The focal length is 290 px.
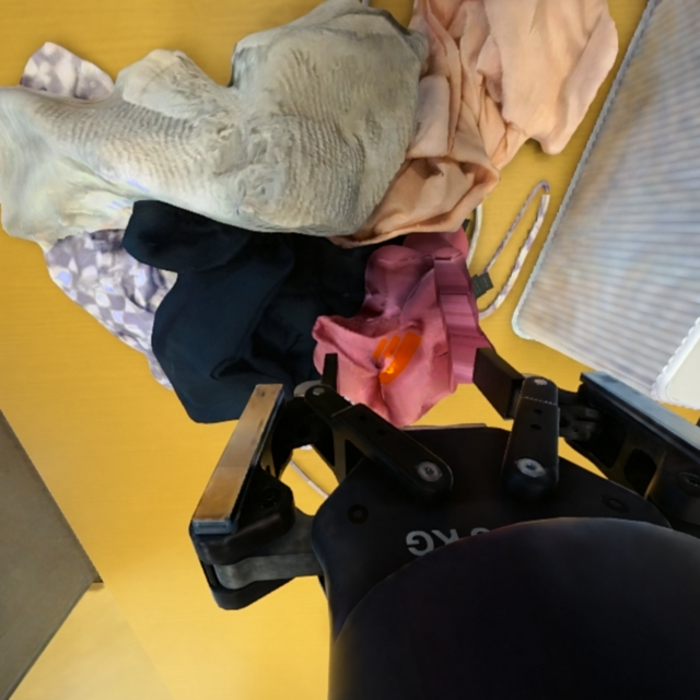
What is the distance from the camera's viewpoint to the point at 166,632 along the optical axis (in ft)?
1.86

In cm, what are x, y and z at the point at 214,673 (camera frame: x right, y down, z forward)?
(-29.2, 69.9, 63.2)

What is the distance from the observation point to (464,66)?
212 mm

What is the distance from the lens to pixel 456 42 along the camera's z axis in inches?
8.29

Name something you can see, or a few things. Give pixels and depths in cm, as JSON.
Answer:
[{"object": "light grey cloth", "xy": [301, 155], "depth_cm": 16.0}]

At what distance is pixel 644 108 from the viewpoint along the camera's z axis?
0.22m

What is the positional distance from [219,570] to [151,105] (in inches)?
11.33

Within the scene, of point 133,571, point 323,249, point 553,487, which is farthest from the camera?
point 133,571

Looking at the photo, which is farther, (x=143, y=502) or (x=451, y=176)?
(x=143, y=502)

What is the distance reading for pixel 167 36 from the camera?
23.7cm

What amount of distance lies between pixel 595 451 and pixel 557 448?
53mm

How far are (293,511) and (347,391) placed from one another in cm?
16.5

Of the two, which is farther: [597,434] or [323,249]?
[323,249]

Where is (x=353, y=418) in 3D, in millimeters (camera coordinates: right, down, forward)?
(1, 22, 94)

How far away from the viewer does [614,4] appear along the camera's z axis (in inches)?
9.21

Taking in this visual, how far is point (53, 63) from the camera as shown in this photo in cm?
23.2

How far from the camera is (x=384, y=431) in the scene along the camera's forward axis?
89mm

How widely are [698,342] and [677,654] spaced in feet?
0.76
